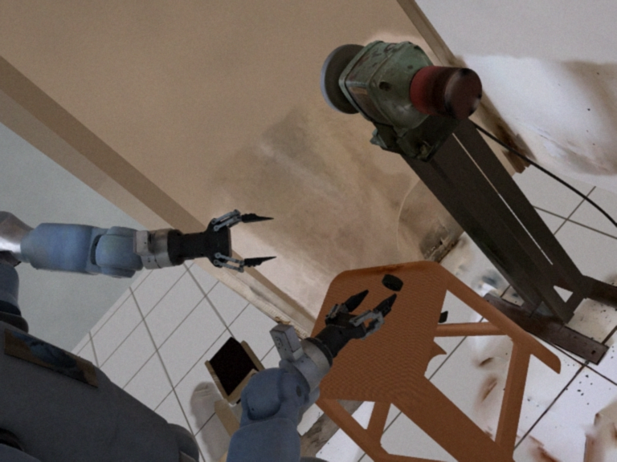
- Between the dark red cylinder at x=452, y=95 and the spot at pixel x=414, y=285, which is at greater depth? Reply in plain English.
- The spot at pixel x=414, y=285 is further away.
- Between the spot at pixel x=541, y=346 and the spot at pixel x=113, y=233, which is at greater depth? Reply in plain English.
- The spot at pixel x=541, y=346 is further away.
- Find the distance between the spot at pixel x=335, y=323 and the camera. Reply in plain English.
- Around 1144 mm.
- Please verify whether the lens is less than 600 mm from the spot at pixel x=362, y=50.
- no
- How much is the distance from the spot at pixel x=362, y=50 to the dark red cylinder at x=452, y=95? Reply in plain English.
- They're about 260 mm apart.
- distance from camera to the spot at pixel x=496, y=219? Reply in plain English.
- Around 1280 mm.
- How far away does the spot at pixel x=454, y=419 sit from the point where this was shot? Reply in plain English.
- About 1147 mm from the camera.
